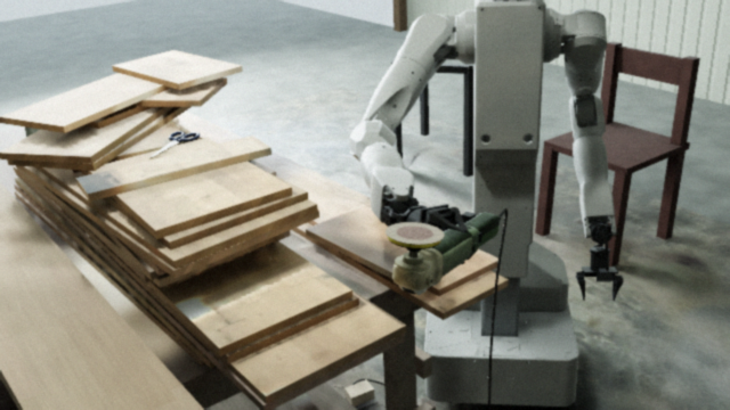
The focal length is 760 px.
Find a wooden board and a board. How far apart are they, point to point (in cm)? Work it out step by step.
Wooden board: at (146, 203), depth ≈ 153.3 cm
Board: at (155, 171), depth ≈ 163.8 cm
Gap in the image plane ≈ 6.9 cm
Depth gap = 163.8 - 153.3 = 10.5 cm
Total distance = sqrt(gap in the image plane^2 + depth gap^2) = sqrt(6.9^2 + 10.5^2) = 12.6 cm
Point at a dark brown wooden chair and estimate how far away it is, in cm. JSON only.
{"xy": [626, 169], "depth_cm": 322.0}
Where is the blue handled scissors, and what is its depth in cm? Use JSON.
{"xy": [168, 146], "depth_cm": 180.9}
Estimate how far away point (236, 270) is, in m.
1.587
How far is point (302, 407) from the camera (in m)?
2.330
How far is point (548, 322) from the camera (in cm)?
263.1
